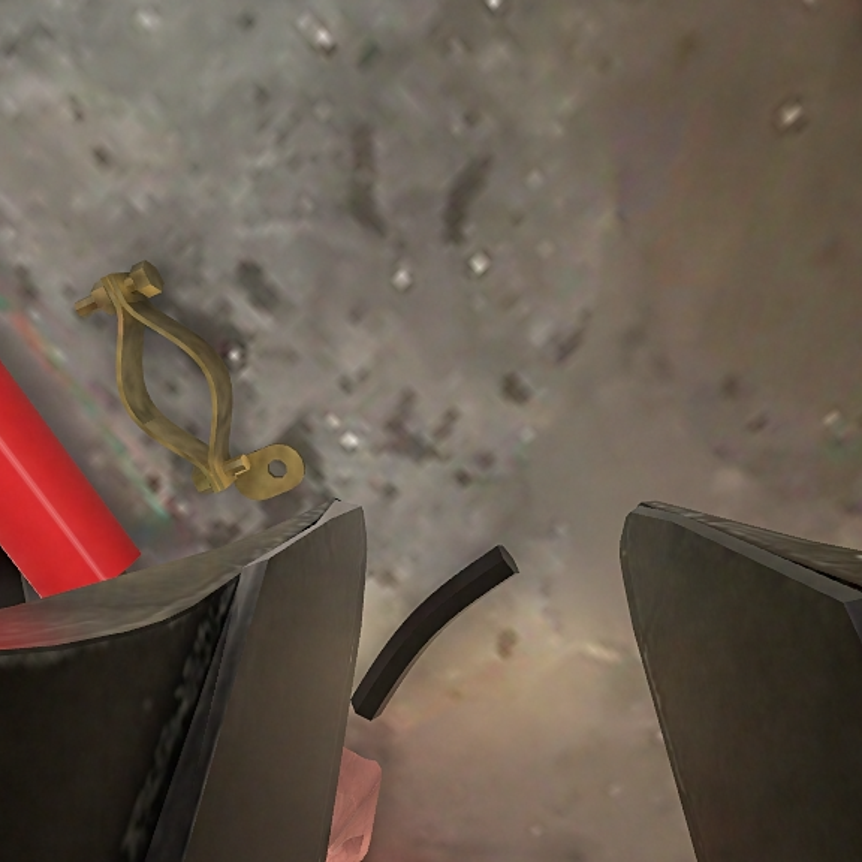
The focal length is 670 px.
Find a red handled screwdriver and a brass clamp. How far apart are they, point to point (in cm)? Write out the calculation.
Red handled screwdriver: at (11, 467), depth ≈ 17.6 cm
Brass clamp: at (217, 469), depth ≈ 18.8 cm
Gap across the image ≈ 5.0 cm
Depth gap = 18.8 - 17.6 = 1.2 cm
Distance = sqrt(gap across the image^2 + depth gap^2) = sqrt(5.0^2 + 1.2^2) = 5.1 cm
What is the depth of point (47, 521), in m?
0.179
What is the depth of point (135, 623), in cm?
4.0
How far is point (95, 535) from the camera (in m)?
0.187
